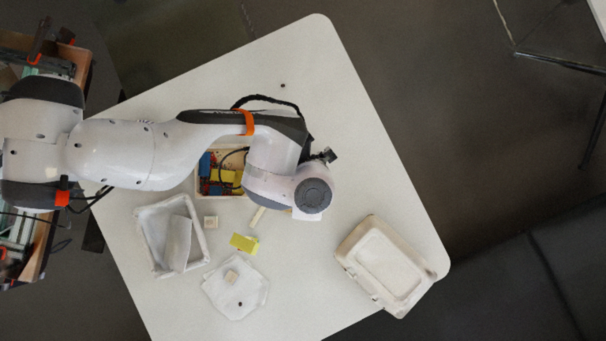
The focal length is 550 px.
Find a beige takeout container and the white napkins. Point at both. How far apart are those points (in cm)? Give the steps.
Beige takeout container: pixel (404, 286), depth ≈ 132.8 cm
White napkins: pixel (219, 291), depth ≈ 137.9 cm
Gap across the image ≈ 45.2 cm
Depth gap = 137.9 - 132.8 = 5.1 cm
Straight-line distance = sqrt(gap across the image^2 + depth gap^2) = sqrt(45.2^2 + 5.1^2) = 45.5 cm
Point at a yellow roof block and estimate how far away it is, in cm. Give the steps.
Position in the image: (252, 247)
Opposite edges: (231, 238), (257, 249)
Size in the image = sqrt((257 - 231)^2 + (249 - 238)^2) = 28 px
Real size ≈ 6.4 cm
Depth = focal length * real size / size in the image = 550 * 6.4 / 28 = 125.7 cm
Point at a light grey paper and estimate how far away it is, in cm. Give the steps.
Position in the image: (180, 227)
Opposite edges: (174, 270), (182, 216)
Size in the image = sqrt((182 - 174)^2 + (270 - 216)^2) = 55 px
Real size ≈ 13.1 cm
Depth = focal length * real size / size in the image = 550 * 13.1 / 55 = 131.0 cm
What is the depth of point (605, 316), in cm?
167.3
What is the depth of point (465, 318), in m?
1.66
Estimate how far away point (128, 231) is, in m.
1.39
